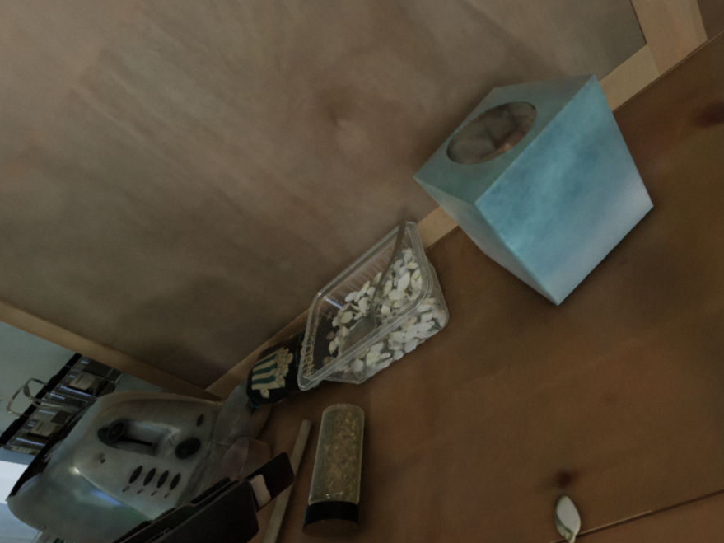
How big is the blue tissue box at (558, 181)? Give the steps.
True size ≈ 16.5 cm
Edges: (478, 104), (620, 241)
Size in pixels = √((620 - 478)² + (241 - 104)²) = 197 px
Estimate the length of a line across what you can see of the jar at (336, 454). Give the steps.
True size ≈ 4.0 cm
Edges: (316, 453), (361, 456)
Size in pixels = √((361 - 316)² + (456 - 453)²) = 45 px
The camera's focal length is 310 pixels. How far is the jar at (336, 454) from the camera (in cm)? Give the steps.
Distance from the camera = focal length × true size / size in pixels = 310 × 4.0 / 45 = 27.6 cm
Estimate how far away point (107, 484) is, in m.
0.357
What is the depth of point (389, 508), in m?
0.246
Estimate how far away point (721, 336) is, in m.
0.177
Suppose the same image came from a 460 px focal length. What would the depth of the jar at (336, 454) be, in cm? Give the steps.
Distance from the camera = focal length × true size / size in pixels = 460 × 4.0 / 45 = 40.9 cm
